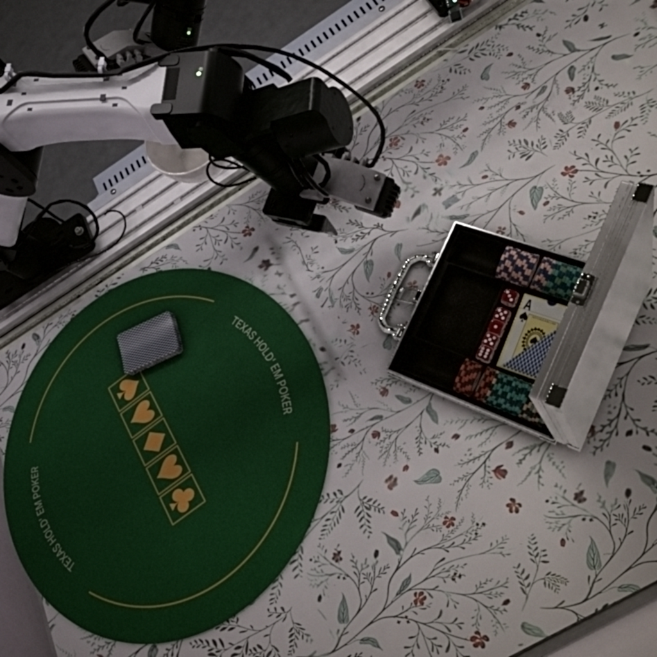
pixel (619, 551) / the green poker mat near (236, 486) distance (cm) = 44.7
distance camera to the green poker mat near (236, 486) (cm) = 89.0
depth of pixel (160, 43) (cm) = 82.3
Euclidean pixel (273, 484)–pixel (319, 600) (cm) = 14.6
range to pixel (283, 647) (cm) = 81.4
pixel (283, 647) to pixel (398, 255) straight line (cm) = 49.3
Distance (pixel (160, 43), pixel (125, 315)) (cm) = 38.7
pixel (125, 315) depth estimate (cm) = 102.6
